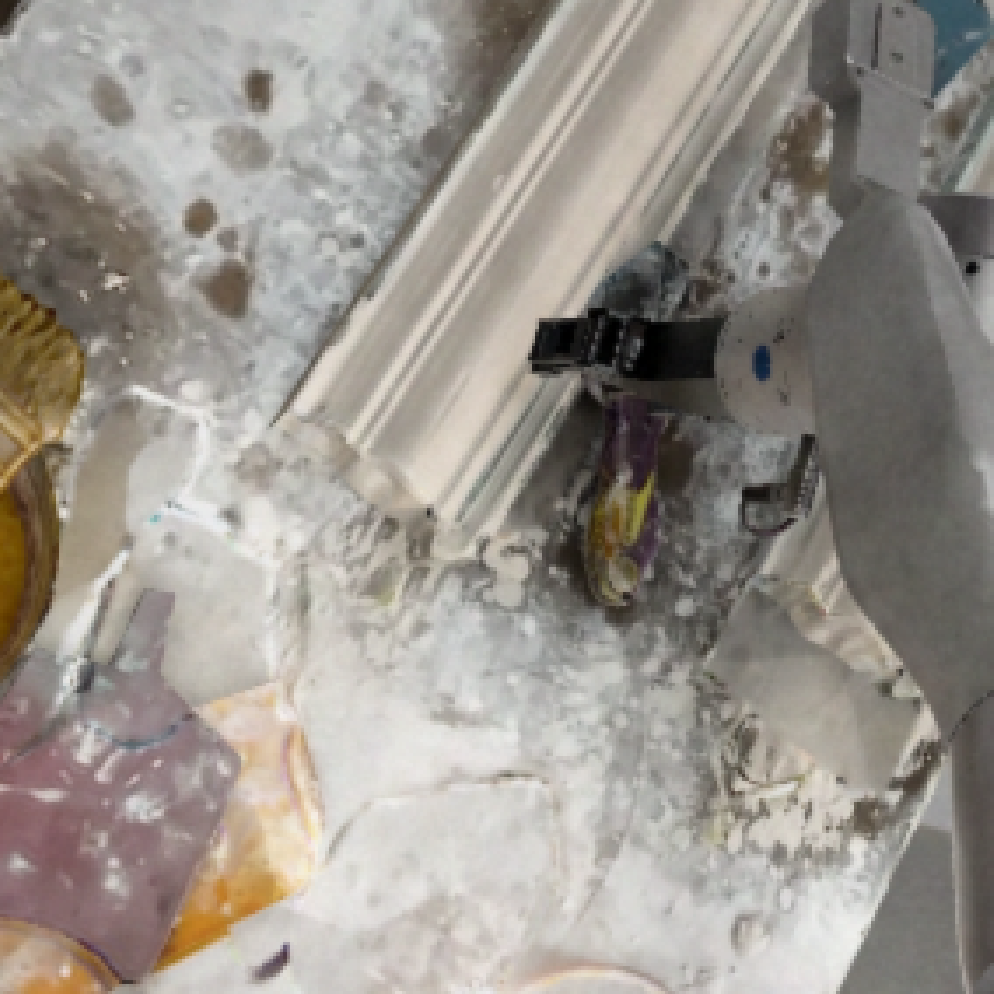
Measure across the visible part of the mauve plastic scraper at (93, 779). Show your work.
Actual size ~ 13.6 cm
Edges: (24, 919), (167, 634)
Size in pixels = sqrt((167 - 24)**2 + (919 - 634)**2) = 319 px
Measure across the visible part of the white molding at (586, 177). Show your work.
Actual size ~ 11.3 cm
Edges: (480, 109), (675, 235)
Size in pixels = sqrt((675 - 480)**2 + (235 - 109)**2) = 232 px
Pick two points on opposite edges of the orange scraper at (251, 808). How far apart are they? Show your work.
Actual size ~ 10.7 cm
Edges: (236, 923), (270, 679)
Size in pixels = sqrt((270 - 236)**2 + (923 - 679)**2) = 246 px
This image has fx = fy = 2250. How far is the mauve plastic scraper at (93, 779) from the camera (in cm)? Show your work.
Distance = focal length * actual size / size in pixels = 2250 * 13.6 / 319 = 95.9 cm
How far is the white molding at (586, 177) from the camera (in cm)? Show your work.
Distance = focal length * actual size / size in pixels = 2250 * 11.3 / 232 = 109.6 cm
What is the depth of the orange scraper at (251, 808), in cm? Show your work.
Distance = focal length * actual size / size in pixels = 2250 * 10.7 / 246 = 97.9 cm
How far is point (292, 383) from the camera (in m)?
1.004
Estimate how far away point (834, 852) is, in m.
1.067
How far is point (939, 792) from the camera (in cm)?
162.0
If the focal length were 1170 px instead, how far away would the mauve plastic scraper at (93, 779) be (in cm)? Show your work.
Distance = focal length * actual size / size in pixels = 1170 * 13.6 / 319 = 49.9 cm
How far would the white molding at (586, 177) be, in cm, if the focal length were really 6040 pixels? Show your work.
Distance = focal length * actual size / size in pixels = 6040 * 11.3 / 232 = 294.2 cm
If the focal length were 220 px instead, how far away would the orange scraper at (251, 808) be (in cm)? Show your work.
Distance = focal length * actual size / size in pixels = 220 * 10.7 / 246 = 9.6 cm
